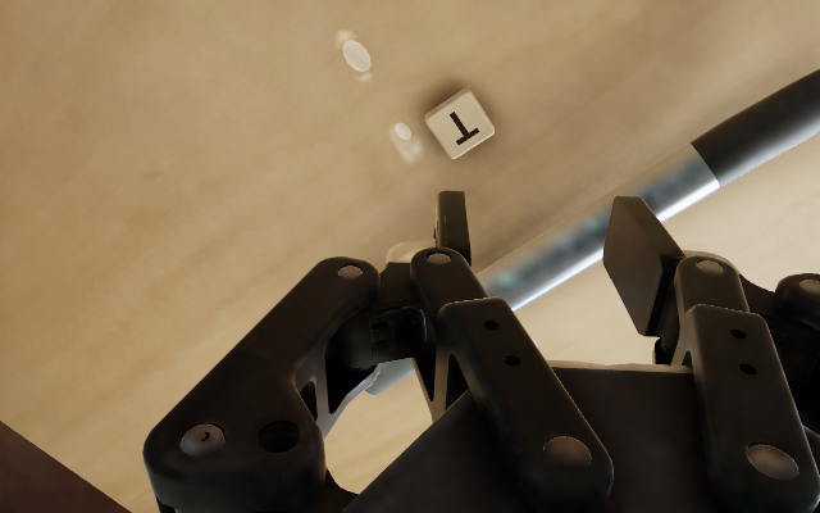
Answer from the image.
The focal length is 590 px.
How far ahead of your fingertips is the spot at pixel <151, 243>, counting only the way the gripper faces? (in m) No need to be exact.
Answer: 0.06 metres
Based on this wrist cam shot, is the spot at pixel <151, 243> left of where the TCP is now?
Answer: yes
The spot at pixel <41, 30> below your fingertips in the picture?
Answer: no
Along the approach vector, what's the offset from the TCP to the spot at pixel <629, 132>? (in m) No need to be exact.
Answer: 0.05 metres
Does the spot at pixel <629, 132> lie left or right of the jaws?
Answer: right
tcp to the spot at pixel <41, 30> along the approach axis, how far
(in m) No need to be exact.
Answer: 0.06 metres
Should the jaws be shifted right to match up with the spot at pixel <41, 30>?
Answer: no
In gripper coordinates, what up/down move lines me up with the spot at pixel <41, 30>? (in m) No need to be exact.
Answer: up 0.04 metres
